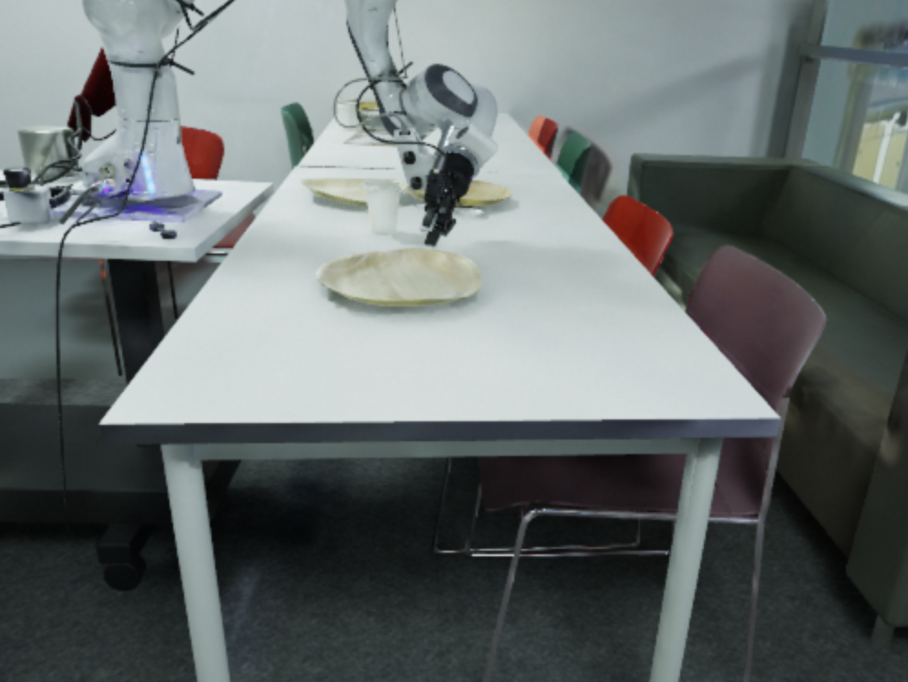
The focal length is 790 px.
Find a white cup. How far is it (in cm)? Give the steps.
Position in the image: (378, 212)
Edge pixels: (382, 180), (382, 234)
Span in the image = 234 - 180 = 54 px
Physical span: about 11.3 cm
Distance from the camera = focal length * physical span / span in the image = 790 * 11.3 / 54 = 165.3 cm
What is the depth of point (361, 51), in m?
1.448
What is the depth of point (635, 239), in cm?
190.9
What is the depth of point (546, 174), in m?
2.250
